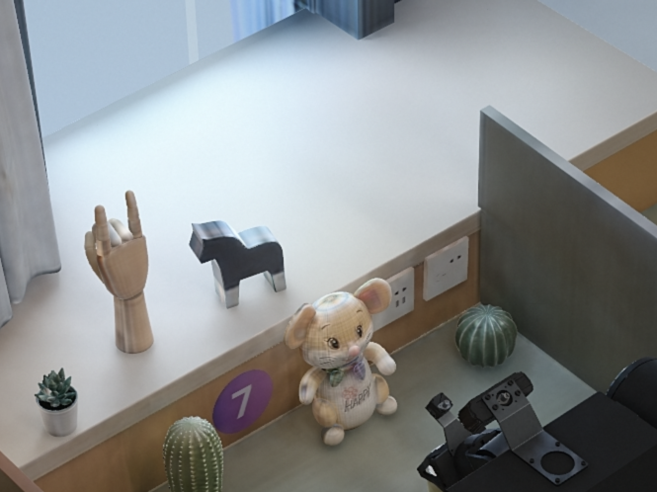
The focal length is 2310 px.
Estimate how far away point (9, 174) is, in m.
3.477
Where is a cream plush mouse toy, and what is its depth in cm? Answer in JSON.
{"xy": [332, 327], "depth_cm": 353.5}
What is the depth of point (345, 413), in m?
3.625
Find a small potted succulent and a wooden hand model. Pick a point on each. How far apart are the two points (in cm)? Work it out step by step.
Small potted succulent: at (56, 387), depth ≈ 336.3 cm
Wooden hand model: at (114, 244), depth ≈ 340.2 cm
Gap in the image plane ≈ 22.7 cm
Depth gap = 340.2 − 336.3 = 3.9 cm
Total distance = √(gap in the image plane² + depth gap²) = √(22.7² + 3.9²) = 23.0 cm
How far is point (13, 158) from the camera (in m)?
3.502
